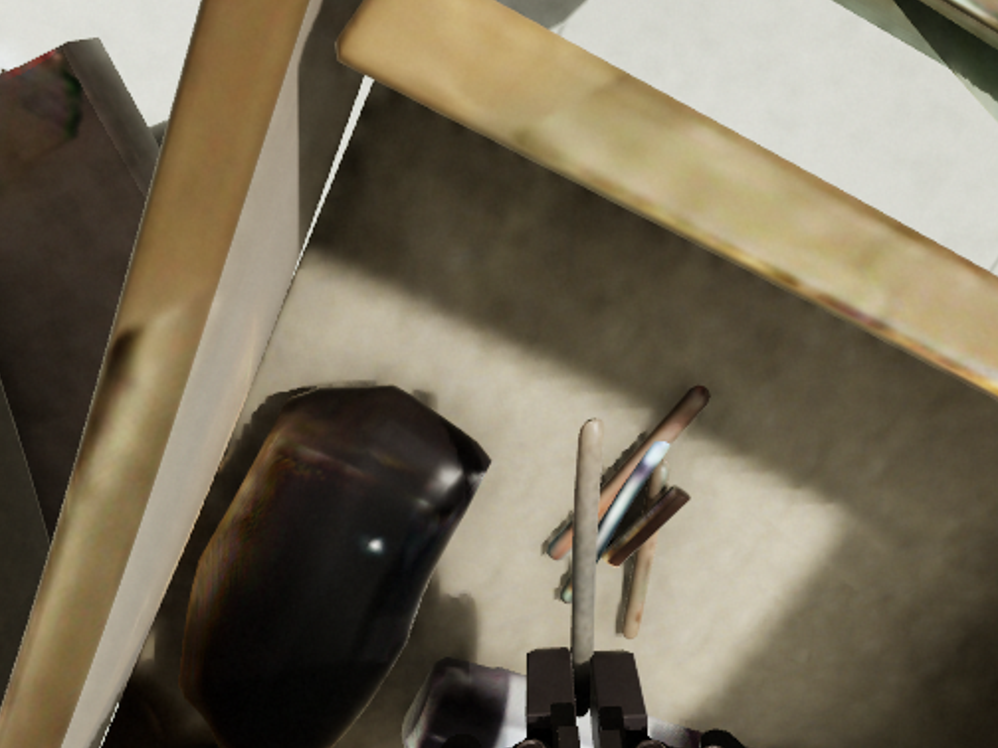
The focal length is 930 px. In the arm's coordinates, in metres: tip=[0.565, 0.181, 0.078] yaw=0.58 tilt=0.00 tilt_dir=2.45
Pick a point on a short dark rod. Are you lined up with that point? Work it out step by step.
Short dark rod: pixel (630, 543)
Where the gripper would land: (567, 552)
Gap right in the image ≈ 0.014 m
Gap up in the image ≈ 0.008 m
Image right, in the arm's axes = (cos(yaw), sin(yaw)) = (cos(0.58), sin(0.58)) = (0.836, 0.548)
Image up, in the arm's axes = (-sin(yaw), cos(yaw)) = (-0.548, 0.836)
Move = gap right · image right + gap up · image up = 0.014 · (0.836, 0.548) + 0.008 · (-0.548, 0.836) = (0.007, 0.014) m
Goal = tip + move = (0.565, 0.181) + (0.007, 0.014) = (0.572, 0.195) m
Distance to move = √(0.007² + 0.014²) = 0.016 m
Lined up (within 0.02 m)? 0.016 < 0.02, so yes
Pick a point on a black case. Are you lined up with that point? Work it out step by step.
Black case: pixel (347, 505)
Where the gripper would land: (567, 552)
Gap right in the image ≈ -0.045 m
Gap up in the image ≈ 0.026 m
Image right, in the arm's axes = (cos(yaw), sin(yaw)) = (cos(0.58), sin(0.58)) = (0.836, 0.548)
Image up, in the arm's axes = (-sin(yaw), cos(yaw)) = (-0.548, 0.836)
Move = gap right · image right + gap up · image up = -0.045 · (0.836, 0.548) + 0.026 · (-0.548, 0.836) = (-0.052, -0.003) m
Goal = tip + move = (0.565, 0.181) + (-0.052, -0.003) = (0.513, 0.178) m
Distance to move = √((-0.052)² + (-0.003)²) = 0.052 m
Lined up (within 0.02 m)? 0.052 ≥ 0.02, so no
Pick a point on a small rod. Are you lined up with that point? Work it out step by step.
Small rod: pixel (688, 406)
Where the gripper would land: (567, 552)
Gap right in the image ≈ 0.024 m
Gap up in the image ≈ 0.039 m
Image right, in the arm's axes = (cos(yaw), sin(yaw)) = (cos(0.58), sin(0.58)) = (0.836, 0.548)
Image up, in the arm's axes = (-sin(yaw), cos(yaw)) = (-0.548, 0.836)
Move = gap right · image right + gap up · image up = 0.024 · (0.836, 0.548) + 0.039 · (-0.548, 0.836) = (-0.001, 0.046) m
Goal = tip + move = (0.565, 0.181) + (-0.001, 0.046) = (0.564, 0.227) m
Distance to move = √((-0.001)² + 0.046²) = 0.046 m
Lined up (within 0.02 m)? 0.046 ≥ 0.02, so no
